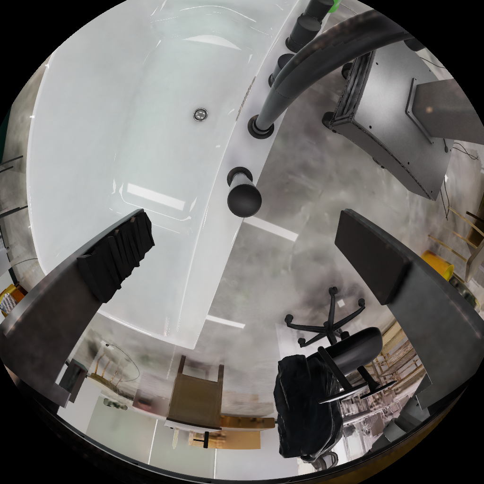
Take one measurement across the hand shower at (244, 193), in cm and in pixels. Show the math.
Physical size ≈ 2.7 cm
Opposite edges: (228, 206), (255, 186)
Apparent size = √((255 - 228)² + (206 - 186)²) = 34 px
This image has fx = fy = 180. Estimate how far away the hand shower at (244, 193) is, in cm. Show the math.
Distance from the camera = focal length · physical size / apparent size = 180 · 2.7 / 34 = 14.3 cm
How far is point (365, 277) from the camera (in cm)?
6.1
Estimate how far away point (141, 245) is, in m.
0.078
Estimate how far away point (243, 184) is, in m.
0.142
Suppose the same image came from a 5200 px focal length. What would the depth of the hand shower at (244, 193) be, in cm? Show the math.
Distance from the camera = focal length · physical size / apparent size = 5200 · 2.7 / 34 = 412.9 cm
